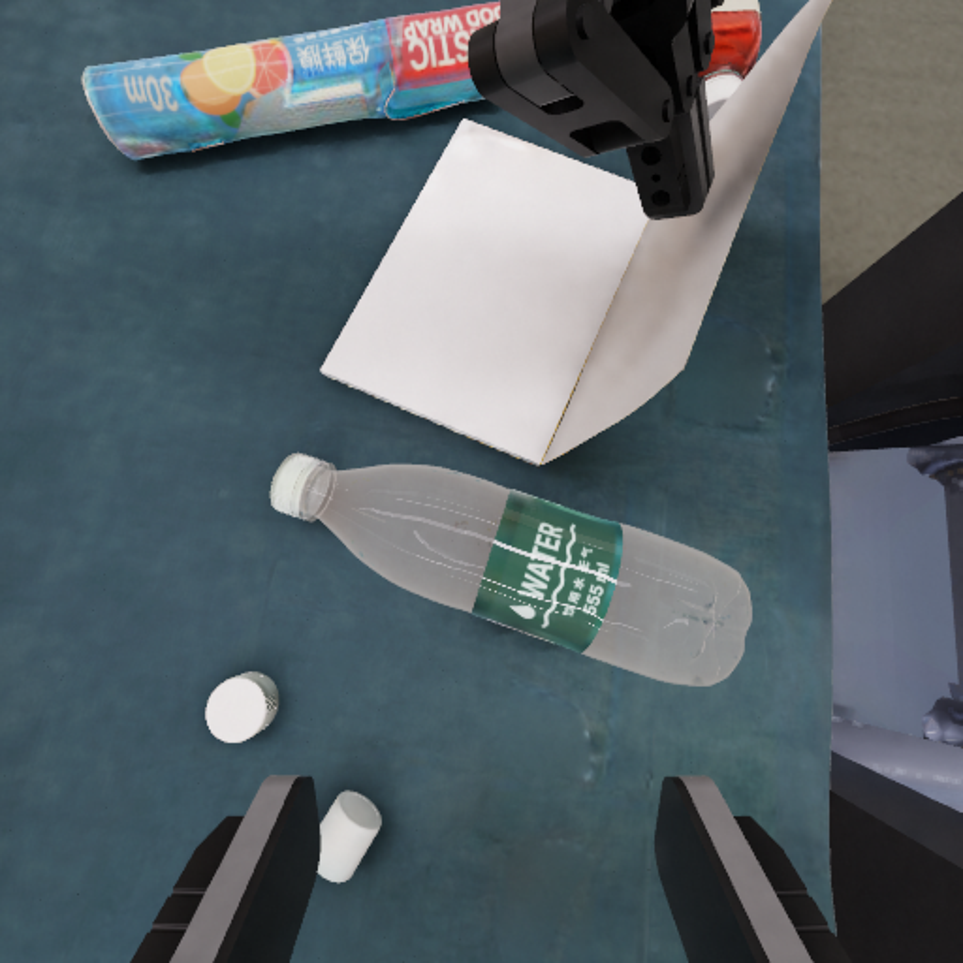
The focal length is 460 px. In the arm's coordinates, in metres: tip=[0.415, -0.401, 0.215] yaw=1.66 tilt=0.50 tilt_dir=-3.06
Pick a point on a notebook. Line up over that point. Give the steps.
Notebook: at (505, 219)
Spot straight below the gripper: (482, 659)
Offset right in the image ≈ 0.015 m
Offset up in the image ≈ 0.274 m
Image right, in the arm's axes = (cos(yaw), sin(yaw)) = (cos(1.66), sin(1.66)) = (-0.089, 0.996)
Image up, in the arm's axes = (-sin(yaw), cos(yaw)) = (-0.996, -0.089)
Move = offset right × image right + offset up × image up = 0.015 × (-0.089, 0.996) + 0.274 × (-0.996, -0.089) = (-0.274, -0.009) m
New position = tip + move = (0.415, -0.401) + (-0.274, -0.009) = (0.141, -0.410) m
Distance to move = √((-0.274)² + (-0.009)²) = 0.274 m
Lined up already (within 0.02 m)? 0.274 ≥ 0.02, so no
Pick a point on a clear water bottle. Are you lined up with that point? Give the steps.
Clear water bottle: at (486, 546)
Spot straight below the gripper: (482, 659)
Offset right in the image ≈ 0.001 m
Offset up in the image ≈ 0.056 m
Image right, in the arm's axes = (cos(yaw), sin(yaw)) = (cos(1.66), sin(1.66)) = (-0.089, 0.996)
Image up, in the arm's axes = (-sin(yaw), cos(yaw)) = (-0.996, -0.089)
Move = offset right × image right + offset up × image up = 0.001 × (-0.089, 0.996) + 0.056 × (-0.996, -0.089) = (-0.056, -0.004) m
New position = tip + move = (0.415, -0.401) + (-0.056, -0.004) = (0.359, -0.405) m
Distance to move = √((-0.056)² + (-0.004)²) = 0.056 m
Lined up (within 0.02 m)? 0.056 ≥ 0.02, so no
